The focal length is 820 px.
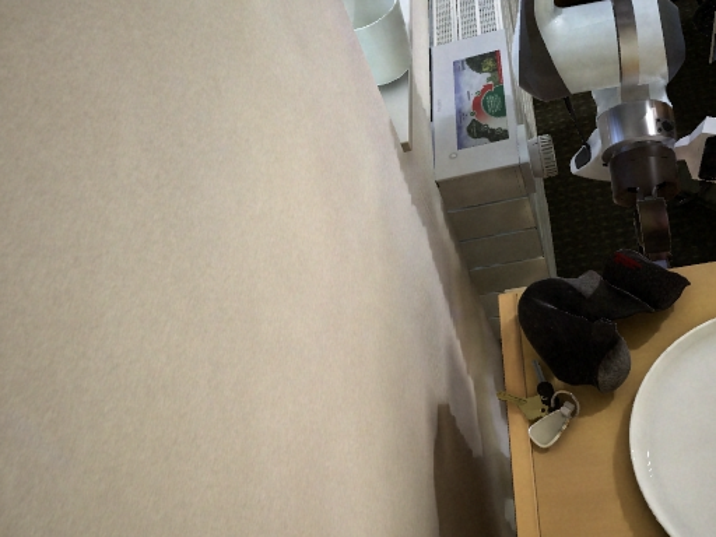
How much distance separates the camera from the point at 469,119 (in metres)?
1.212

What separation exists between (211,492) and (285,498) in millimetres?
92

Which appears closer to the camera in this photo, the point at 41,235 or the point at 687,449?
the point at 41,235

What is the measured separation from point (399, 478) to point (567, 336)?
195mm

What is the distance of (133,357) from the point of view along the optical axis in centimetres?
36.5

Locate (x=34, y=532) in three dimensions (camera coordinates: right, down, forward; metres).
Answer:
(-0.113, 0.092, 0.288)

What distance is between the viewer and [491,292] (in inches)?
54.09

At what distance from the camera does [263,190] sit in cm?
54.5

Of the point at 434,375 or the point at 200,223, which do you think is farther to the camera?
the point at 434,375

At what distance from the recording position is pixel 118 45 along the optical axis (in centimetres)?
39.9

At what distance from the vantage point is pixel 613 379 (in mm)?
725

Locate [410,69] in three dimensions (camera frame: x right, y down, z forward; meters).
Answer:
(0.068, -0.260, 1.068)

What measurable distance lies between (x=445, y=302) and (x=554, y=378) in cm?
31.6

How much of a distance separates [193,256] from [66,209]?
105 millimetres

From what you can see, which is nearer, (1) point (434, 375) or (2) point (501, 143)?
(1) point (434, 375)

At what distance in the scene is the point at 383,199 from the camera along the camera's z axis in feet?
2.811

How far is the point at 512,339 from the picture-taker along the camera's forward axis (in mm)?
815
